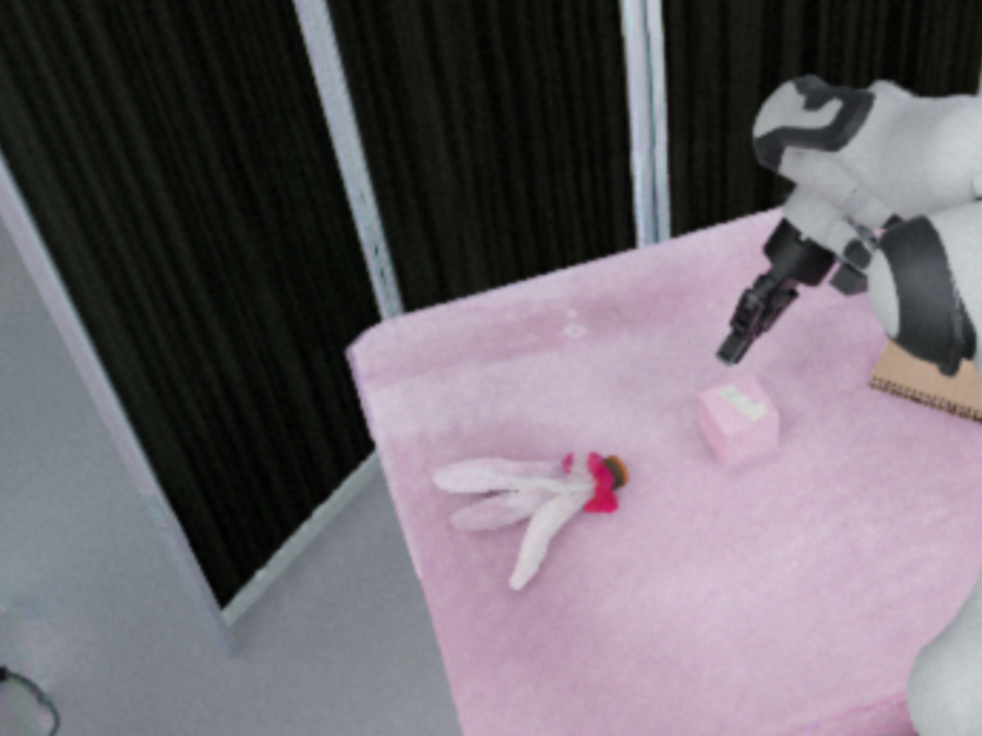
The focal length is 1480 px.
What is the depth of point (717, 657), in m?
1.570
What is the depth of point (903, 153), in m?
1.168
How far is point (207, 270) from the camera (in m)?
2.010
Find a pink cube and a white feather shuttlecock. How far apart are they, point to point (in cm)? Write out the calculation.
Pink cube: at (740, 431), depth ≈ 168.1 cm
White feather shuttlecock: at (585, 476), depth ≈ 169.1 cm
Difference in the image plane ≈ 18.4 cm
Depth difference = 169.1 - 168.1 = 1.0 cm
Total distance = √(difference in the image plane² + depth difference²) = √(18.4² + 1.0²) = 18.4 cm
